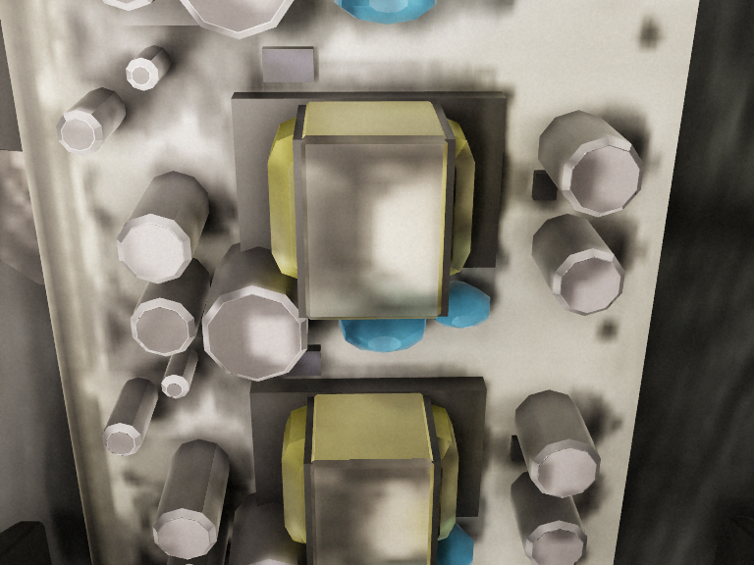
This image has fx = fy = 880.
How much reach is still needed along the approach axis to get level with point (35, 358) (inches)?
~0.2 in.
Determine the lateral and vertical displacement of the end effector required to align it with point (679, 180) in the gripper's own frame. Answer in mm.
Right 33 mm and up 48 mm.
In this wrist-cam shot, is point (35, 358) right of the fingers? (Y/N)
N.
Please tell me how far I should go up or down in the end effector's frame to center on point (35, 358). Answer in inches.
Up 1.1 in.
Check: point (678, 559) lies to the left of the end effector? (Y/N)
N.
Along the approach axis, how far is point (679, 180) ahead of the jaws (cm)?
~0.6 cm.
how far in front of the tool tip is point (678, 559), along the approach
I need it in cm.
~0.7 cm.
